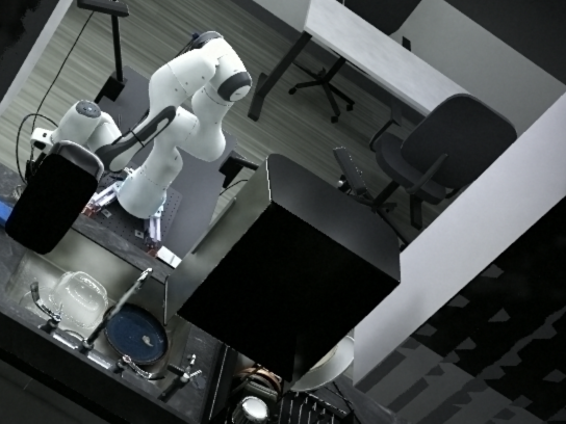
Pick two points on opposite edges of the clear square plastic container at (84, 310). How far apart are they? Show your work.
Physical size: about 14.7 cm
Edge pixels: (65, 318), (94, 279)
Size in the image = sqrt((94 - 65)^2 + (318 - 279)^2) = 49 px
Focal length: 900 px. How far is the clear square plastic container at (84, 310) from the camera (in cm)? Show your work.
Distance from the camera = focal length * physical size / size in the image = 900 * 14.7 / 49 = 270.0 cm
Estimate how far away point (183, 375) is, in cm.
222.0
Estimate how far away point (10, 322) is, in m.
2.121
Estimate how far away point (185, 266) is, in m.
2.077
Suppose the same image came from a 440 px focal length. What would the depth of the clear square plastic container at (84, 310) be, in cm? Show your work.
Distance from the camera = focal length * physical size / size in the image = 440 * 14.7 / 49 = 132.0 cm
